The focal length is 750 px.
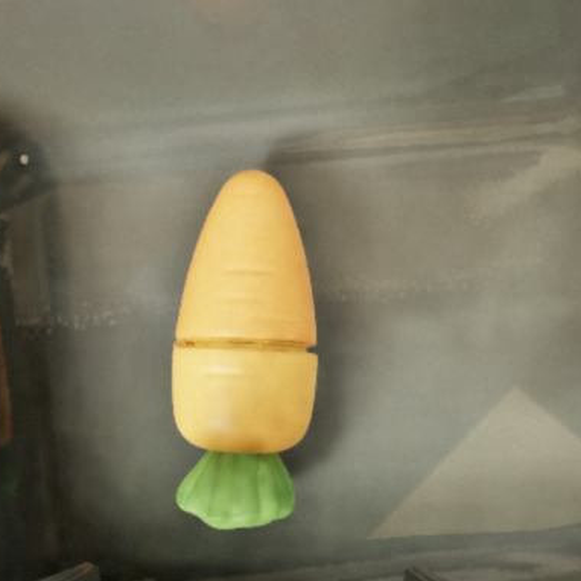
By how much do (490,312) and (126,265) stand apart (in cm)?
10.6

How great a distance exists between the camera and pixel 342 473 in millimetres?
215

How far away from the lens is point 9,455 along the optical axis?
0.678ft

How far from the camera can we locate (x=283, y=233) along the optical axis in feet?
0.625

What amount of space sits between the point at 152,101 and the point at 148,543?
0.124 metres

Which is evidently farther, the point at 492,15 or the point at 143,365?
the point at 143,365

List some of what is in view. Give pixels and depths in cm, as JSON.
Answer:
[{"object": "orange carrot", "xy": [254, 266], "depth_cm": 18.4}]

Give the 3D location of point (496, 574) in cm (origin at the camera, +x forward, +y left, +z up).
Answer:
(21.0, -5.8, -8.0)

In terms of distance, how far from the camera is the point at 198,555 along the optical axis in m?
0.212

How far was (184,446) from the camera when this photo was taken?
0.702ft

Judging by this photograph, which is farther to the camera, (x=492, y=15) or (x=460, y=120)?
(x=460, y=120)

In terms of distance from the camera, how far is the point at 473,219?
8.71 inches

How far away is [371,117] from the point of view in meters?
0.218

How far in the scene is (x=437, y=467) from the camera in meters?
0.216

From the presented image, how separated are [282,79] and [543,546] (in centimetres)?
14.9

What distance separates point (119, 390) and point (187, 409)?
1.56 inches

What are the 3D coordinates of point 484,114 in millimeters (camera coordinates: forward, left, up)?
(220, -55, 50)
